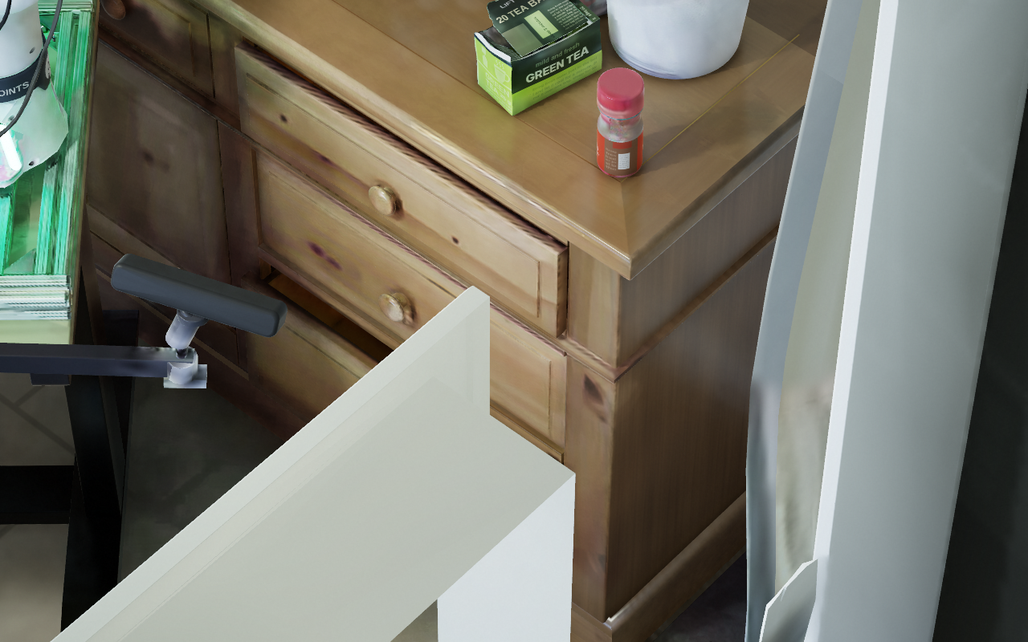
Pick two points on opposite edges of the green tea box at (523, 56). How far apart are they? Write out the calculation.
Physical size ≈ 15.2 cm
Endpoints: (477, 60), (601, 51)
Apparent size = √((601 − 477)² + (60 − 51)²) = 124 px
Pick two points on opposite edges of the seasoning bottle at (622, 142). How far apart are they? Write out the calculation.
Physical size ≈ 5.3 cm
Endpoints: (596, 142), (643, 142)
Apparent size = 643 − 596 = 47 px
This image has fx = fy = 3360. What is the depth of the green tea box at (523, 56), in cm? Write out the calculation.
Depth = focal length × physical size / apparent size = 3360 × 15.2 / 124 = 411.9 cm
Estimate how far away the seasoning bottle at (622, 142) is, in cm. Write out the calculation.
Depth = focal length × physical size / apparent size = 3360 × 5.3 / 47 = 378.9 cm
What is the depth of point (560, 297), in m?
4.037
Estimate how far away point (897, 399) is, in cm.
278.4
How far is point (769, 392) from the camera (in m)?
3.196
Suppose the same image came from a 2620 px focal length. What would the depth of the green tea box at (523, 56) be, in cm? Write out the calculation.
Depth = focal length × physical size / apparent size = 2620 × 15.2 / 124 = 321.2 cm
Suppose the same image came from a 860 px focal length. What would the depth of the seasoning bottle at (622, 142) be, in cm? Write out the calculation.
Depth = focal length × physical size / apparent size = 860 × 5.3 / 47 = 97.0 cm
